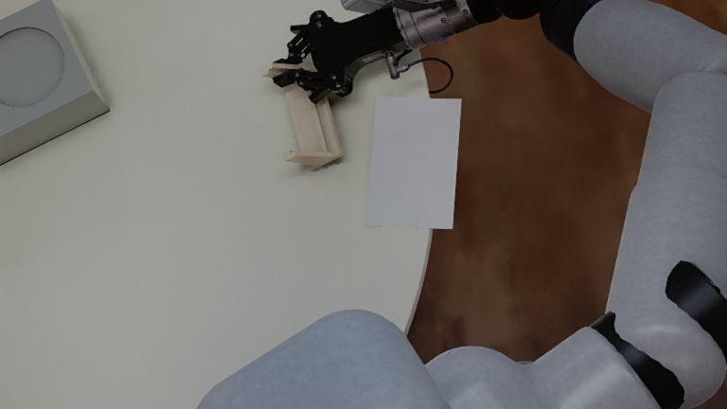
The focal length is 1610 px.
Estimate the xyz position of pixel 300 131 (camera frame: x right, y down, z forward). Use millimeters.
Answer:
(-66, -77, 1679)

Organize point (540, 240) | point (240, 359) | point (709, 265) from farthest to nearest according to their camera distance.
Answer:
point (540, 240)
point (240, 359)
point (709, 265)

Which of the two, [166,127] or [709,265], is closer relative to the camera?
[709,265]

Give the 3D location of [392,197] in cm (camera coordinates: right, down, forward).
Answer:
(3.0, -0.7, 165.7)

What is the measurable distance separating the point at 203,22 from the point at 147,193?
0.198 meters

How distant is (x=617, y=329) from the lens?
43.72 inches

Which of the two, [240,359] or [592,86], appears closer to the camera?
[240,359]

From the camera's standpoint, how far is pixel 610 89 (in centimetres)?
142.2

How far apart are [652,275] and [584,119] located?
1.331 m

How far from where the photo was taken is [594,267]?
7.806ft

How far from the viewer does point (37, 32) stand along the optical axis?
1.690 metres

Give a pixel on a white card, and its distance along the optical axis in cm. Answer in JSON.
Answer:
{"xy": [418, 197], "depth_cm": 165.4}

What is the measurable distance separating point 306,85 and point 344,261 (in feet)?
0.605

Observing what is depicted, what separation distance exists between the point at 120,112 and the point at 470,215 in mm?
827

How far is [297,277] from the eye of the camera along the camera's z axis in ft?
5.407

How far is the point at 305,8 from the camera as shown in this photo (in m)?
1.727

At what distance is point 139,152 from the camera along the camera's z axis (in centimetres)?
170.7

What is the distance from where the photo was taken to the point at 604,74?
1.409 m
